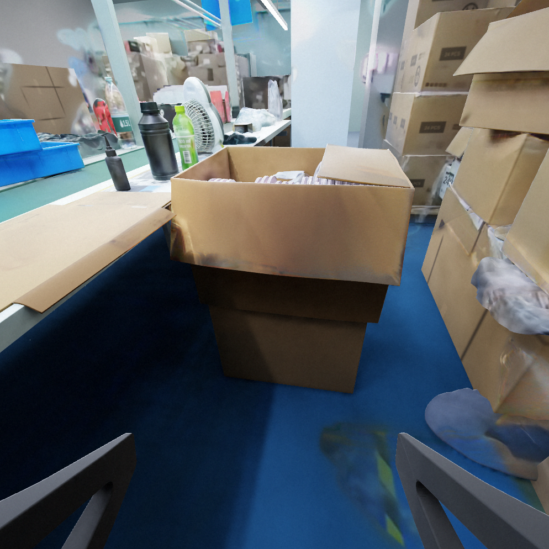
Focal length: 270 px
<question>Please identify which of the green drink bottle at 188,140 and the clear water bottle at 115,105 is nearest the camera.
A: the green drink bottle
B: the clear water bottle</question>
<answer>A</answer>
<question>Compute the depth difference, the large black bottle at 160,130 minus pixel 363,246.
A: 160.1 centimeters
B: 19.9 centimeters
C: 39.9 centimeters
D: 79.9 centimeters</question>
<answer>B</answer>
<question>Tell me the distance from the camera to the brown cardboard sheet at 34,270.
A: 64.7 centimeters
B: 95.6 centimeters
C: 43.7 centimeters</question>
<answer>C</answer>
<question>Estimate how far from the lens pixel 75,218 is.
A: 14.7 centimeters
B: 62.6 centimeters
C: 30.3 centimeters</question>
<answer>B</answer>
